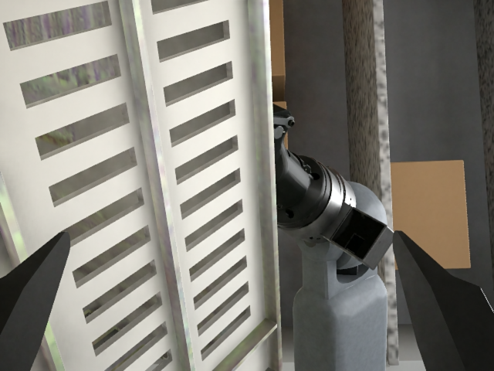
Wrist image vertical direction from the tool axis for point (260, 63): Up.
closest to claw, point (45, 32) or point (210, 128): Point (210, 128).
point (260, 63) left/right of gripper: Right.
forward reach from the jaw tips to point (260, 63): 124 mm.
